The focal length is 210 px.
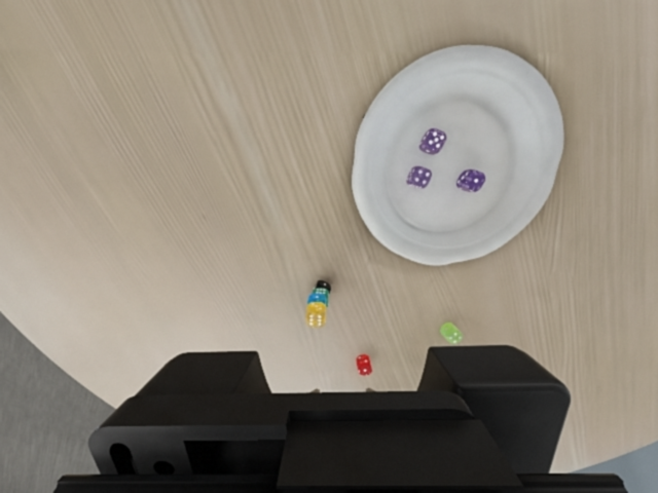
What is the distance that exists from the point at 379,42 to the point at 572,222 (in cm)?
21.8

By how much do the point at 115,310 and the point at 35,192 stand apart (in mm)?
126

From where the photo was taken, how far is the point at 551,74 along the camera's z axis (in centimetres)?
15.4

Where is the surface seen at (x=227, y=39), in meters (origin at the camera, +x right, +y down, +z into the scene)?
(-0.075, -0.153, 0.154)

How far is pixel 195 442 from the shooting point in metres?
0.03

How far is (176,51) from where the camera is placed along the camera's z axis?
157mm

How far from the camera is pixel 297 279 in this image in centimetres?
20.2

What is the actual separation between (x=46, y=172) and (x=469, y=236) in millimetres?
371

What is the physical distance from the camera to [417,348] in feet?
0.72

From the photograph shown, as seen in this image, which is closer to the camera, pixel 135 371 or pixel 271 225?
pixel 271 225

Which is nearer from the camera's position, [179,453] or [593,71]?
[179,453]

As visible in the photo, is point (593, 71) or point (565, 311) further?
point (565, 311)

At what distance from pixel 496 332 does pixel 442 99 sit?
222 millimetres

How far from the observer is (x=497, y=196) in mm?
176

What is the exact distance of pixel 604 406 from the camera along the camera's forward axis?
0.23m

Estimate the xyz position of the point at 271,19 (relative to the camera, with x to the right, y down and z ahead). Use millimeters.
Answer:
(-41, -164, 150)

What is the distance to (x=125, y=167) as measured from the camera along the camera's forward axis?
17.9 cm
